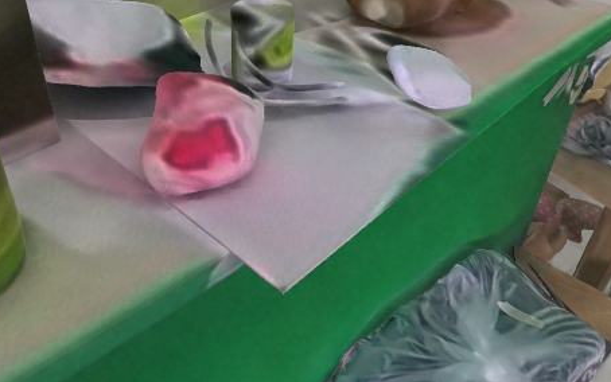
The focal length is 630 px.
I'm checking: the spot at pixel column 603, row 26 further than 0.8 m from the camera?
no

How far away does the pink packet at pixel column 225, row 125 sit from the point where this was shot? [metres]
0.352

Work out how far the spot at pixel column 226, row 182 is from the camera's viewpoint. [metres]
0.349

